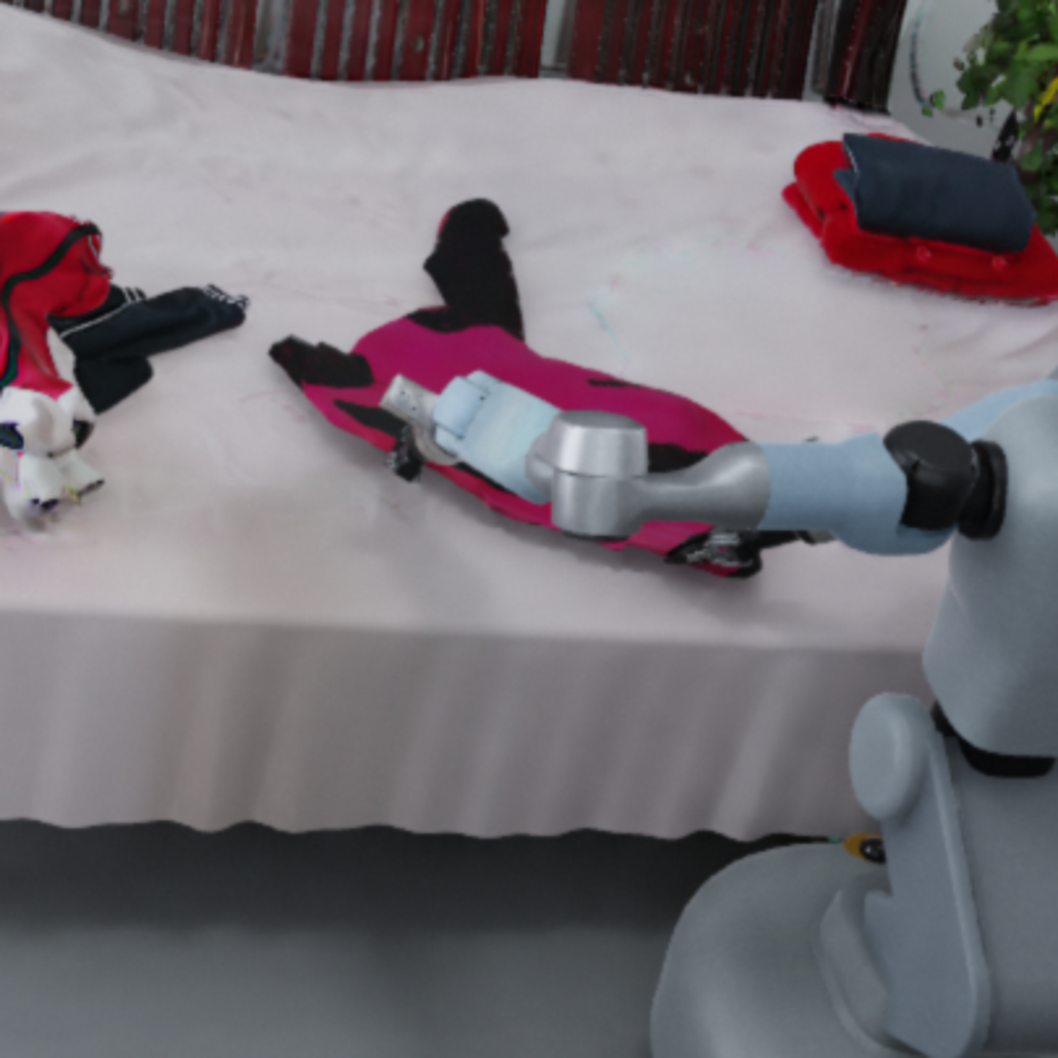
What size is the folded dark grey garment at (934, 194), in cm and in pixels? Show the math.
Physical span ≈ 32.2 cm
Opposite edges: (833, 179), (1036, 211)
Span in the image = sqrt((1036 - 833)^2 + (211 - 179)^2) = 206 px
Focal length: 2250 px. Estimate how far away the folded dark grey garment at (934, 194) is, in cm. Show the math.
Depth = focal length * physical span / span in the image = 2250 * 32.2 / 206 = 351.7 cm
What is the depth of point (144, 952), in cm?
276.2
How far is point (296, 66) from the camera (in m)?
3.778
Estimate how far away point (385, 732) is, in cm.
267.2
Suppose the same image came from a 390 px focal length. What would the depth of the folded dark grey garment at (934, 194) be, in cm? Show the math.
Depth = focal length * physical span / span in the image = 390 * 32.2 / 206 = 61.0 cm
